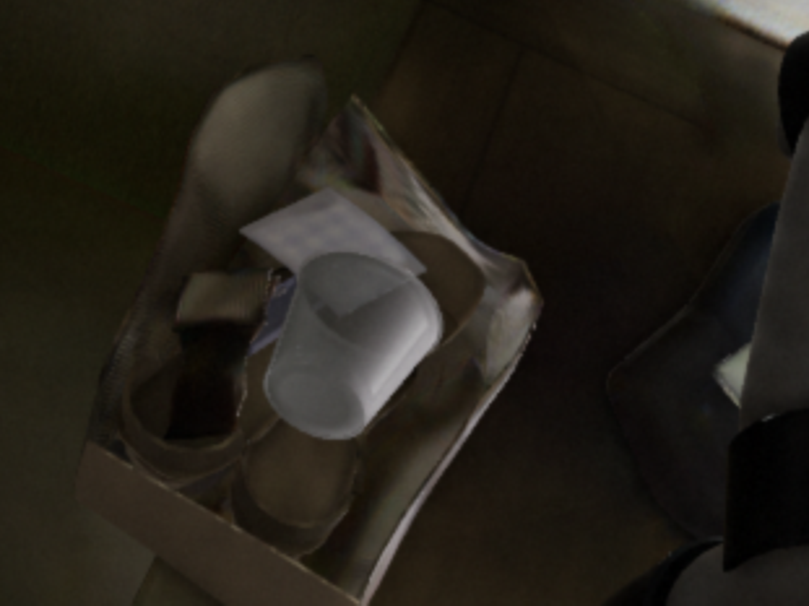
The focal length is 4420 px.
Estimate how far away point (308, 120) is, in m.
2.551
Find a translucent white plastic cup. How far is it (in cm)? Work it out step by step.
Location: (342, 292)
Edges: (327, 439), (383, 257)
Size in the image = sqrt((383 - 327)**2 + (439 - 257)**2) = 190 px
Actual size ~ 10.3 cm
Distance from the camera = focal length * actual size / size in the image = 4420 * 10.3 / 190 = 239.6 cm
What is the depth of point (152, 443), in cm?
234.9
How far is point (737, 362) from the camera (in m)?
2.530
